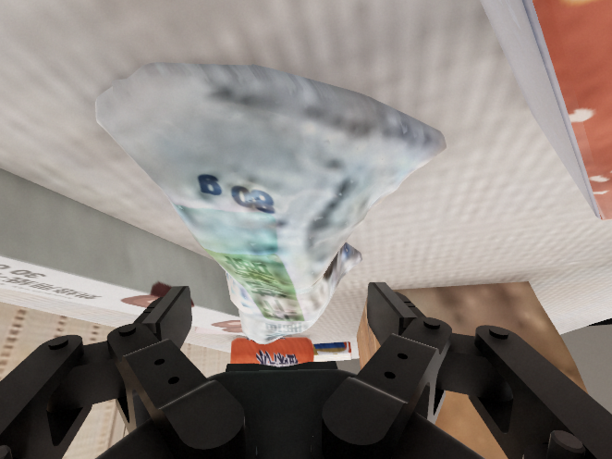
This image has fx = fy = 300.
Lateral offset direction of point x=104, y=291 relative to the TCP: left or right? Left.
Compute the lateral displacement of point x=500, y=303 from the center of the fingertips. 20.9 centimetres to the right.
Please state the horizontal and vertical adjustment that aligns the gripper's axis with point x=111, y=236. 8.7 centimetres to the left / 2.9 centimetres up.
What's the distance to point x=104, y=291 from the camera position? 15.9 centimetres.
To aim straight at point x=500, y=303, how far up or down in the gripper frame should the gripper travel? 6.3 centimetres down.
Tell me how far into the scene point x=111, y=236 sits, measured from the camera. 15.7 centimetres.
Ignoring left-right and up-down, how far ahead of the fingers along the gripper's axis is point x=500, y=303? 11.9 centimetres.
